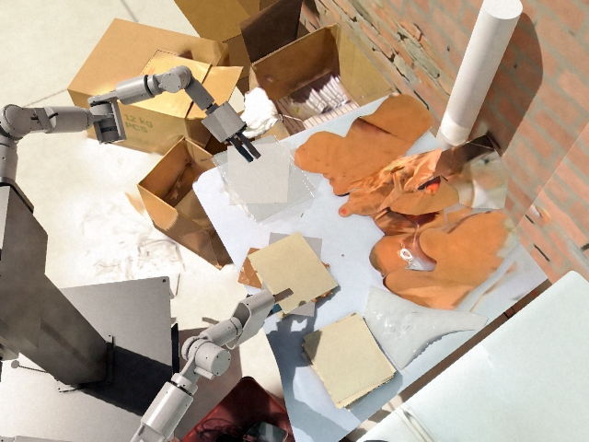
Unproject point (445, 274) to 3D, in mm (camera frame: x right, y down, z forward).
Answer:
(428, 152, 1648)

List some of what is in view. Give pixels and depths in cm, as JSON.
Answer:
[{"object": "crumpled clear plastic bag", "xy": [395, 334], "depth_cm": 152.4}]

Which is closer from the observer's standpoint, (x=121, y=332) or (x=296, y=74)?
(x=121, y=332)

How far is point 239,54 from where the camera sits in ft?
9.955

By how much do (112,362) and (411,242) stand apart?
42.00 inches

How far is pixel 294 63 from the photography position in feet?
7.910

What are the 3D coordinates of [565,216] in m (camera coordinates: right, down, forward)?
(0.815, -0.012, 1.754)

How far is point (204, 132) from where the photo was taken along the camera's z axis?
268.3 cm

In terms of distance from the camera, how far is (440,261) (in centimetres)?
166.6

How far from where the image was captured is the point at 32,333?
1.329 metres

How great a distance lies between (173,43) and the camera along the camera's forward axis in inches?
104.14

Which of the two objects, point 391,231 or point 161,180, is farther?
point 161,180

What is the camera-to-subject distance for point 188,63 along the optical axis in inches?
101.55

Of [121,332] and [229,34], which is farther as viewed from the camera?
[229,34]

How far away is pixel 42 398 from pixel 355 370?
1.069 metres

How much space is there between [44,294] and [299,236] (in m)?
0.704

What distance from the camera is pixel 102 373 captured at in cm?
189.0

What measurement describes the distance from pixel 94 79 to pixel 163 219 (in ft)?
2.372
